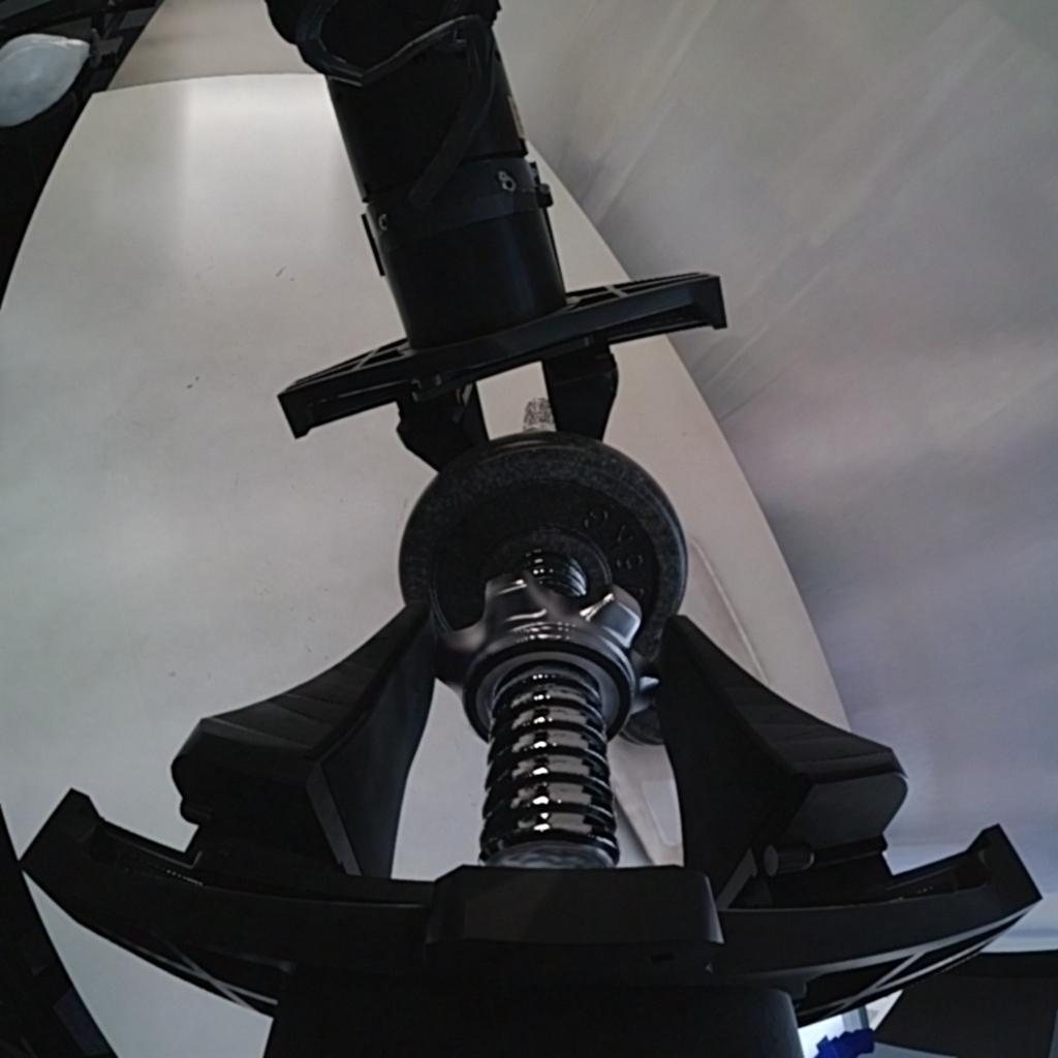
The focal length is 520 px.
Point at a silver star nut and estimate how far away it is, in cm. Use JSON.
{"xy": [608, 630], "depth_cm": 11.0}
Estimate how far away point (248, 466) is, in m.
0.344
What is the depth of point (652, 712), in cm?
36.4
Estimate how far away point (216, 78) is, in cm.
51.8
